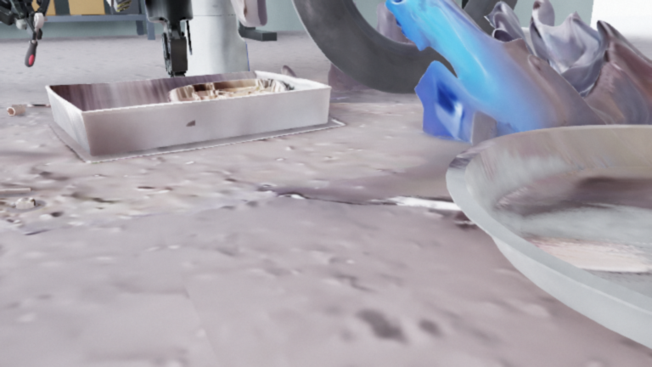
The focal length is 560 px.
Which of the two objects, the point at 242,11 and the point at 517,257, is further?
the point at 242,11

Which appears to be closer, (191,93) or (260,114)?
(260,114)

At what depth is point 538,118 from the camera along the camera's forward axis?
0.67m

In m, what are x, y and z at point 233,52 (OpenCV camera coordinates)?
(-0.198, -0.282, 1.211)

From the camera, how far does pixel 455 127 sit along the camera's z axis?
28.61 inches

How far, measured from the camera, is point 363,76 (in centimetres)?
98.6

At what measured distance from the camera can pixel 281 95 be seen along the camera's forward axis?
76.3cm

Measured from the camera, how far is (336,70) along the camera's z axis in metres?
1.08

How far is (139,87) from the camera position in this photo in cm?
89.4

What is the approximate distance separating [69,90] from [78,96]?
0.01 meters

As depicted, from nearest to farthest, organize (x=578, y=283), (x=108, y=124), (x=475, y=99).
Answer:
(x=578, y=283) → (x=108, y=124) → (x=475, y=99)

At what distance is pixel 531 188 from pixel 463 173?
0.12 metres

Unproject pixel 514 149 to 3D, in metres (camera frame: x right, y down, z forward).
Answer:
(0.180, -0.033, 0.537)

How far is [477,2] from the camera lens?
109.5 cm

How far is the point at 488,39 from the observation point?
2.219ft

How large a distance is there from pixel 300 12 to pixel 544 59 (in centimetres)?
39.8

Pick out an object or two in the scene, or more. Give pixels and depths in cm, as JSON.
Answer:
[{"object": "grey metal tray", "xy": [132, 104], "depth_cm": 89.3}, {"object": "small ratchet", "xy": [37, 24], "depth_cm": 102.7}]

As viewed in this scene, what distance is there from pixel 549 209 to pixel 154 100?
0.66 m
